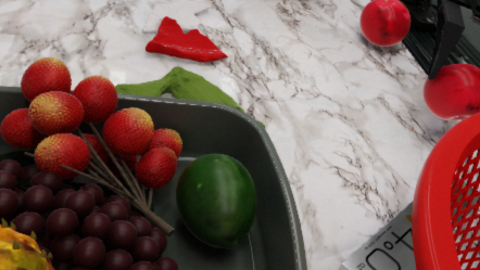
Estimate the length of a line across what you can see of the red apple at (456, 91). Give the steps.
True span: about 7.2 cm
Opposite edges: (456, 63), (456, 120)
Apparent span = 120 - 63 = 57 px
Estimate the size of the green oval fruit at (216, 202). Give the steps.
True span: about 7.6 cm
Opposite edges: (216, 154), (216, 247)
Apparent span = 247 - 154 = 93 px
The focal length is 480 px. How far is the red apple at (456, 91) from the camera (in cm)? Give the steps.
Distance = focal length * true span / apparent span = 480 * 7.2 / 57 = 60.6 cm
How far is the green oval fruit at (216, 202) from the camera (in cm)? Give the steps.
Distance = focal length * true span / apparent span = 480 * 7.6 / 93 = 39.2 cm
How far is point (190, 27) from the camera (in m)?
0.686
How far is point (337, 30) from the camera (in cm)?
81.6
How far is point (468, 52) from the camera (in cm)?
87.3
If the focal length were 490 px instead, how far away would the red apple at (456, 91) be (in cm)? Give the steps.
Distance = focal length * true span / apparent span = 490 * 7.2 / 57 = 61.9 cm
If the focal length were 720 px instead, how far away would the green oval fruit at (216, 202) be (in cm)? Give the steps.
Distance = focal length * true span / apparent span = 720 * 7.6 / 93 = 58.8 cm
